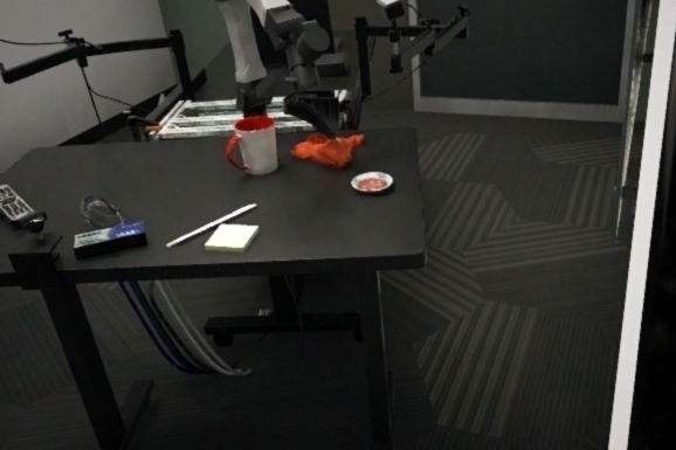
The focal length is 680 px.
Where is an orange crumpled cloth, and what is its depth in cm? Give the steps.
Location: (335, 157)
Endpoints: (290, 151), (352, 151)
Size in the image = 352 − 290 = 62 px
True size ≈ 14.8 cm
Depth = focal length × true size / size in the image = 680 × 14.8 / 62 = 162.3 cm
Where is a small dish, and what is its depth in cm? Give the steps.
Location: (364, 186)
Endpoints: (352, 182), (391, 182)
Size in the image = 391 − 352 = 39 px
True size ≈ 8.3 cm
Depth = focal length × true size / size in the image = 680 × 8.3 / 39 = 144.7 cm
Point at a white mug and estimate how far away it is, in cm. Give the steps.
Location: (263, 161)
Endpoints: (249, 116), (253, 174)
Size in the image = √((253 − 249)² + (174 − 116)²) = 58 px
True size ≈ 13.2 cm
Depth = focal length × true size / size in the image = 680 × 13.2 / 58 = 154.8 cm
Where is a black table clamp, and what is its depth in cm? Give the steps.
Location: (33, 269)
Endpoints: (33, 211), (38, 289)
Size in the image = √((38 − 33)² + (289 − 211)²) = 78 px
True size ≈ 14.4 cm
Depth = focal length × true size / size in the image = 680 × 14.4 / 78 = 125.5 cm
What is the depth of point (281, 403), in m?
2.050
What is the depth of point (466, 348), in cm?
220.4
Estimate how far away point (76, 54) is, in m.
1.705
